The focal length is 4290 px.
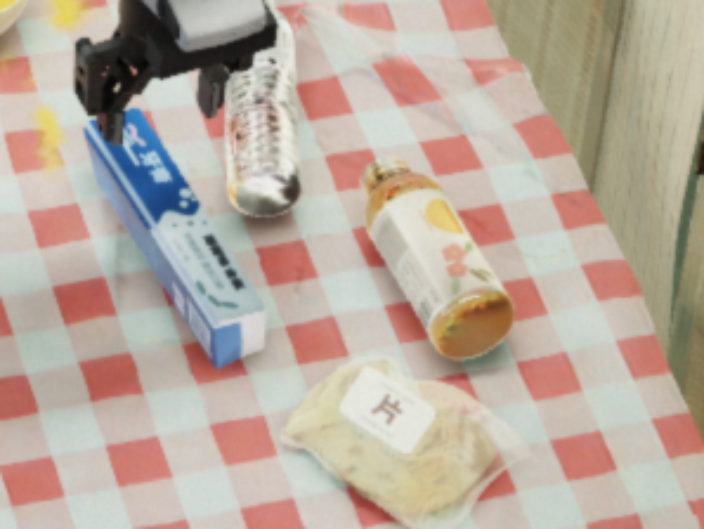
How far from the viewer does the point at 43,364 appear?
10.357ft

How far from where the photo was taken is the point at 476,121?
10.989 feet

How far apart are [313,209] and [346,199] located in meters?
0.03

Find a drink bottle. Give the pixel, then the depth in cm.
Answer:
[421,263], 317.3 cm

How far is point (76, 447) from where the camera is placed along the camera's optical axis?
10.195 ft

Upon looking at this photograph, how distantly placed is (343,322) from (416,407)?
0.14 m

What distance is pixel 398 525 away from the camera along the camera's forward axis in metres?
3.08

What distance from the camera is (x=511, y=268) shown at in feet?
10.66

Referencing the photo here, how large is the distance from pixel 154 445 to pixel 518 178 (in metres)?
0.39

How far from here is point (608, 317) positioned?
3.22 metres

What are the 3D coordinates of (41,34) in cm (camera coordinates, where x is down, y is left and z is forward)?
(-18.2, 24.5, 338.5)

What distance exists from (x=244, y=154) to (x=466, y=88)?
0.22 m

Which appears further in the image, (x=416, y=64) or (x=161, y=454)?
(x=416, y=64)

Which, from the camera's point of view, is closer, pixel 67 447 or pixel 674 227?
pixel 67 447

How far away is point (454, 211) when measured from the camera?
10.552 ft

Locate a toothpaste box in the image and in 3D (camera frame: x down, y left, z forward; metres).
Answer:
(235,315), at (0.037, 0.086, 3.141)

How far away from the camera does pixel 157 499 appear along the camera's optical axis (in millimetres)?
3081

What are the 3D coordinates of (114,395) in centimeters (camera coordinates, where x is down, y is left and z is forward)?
(9.6, 17.4, 313.9)
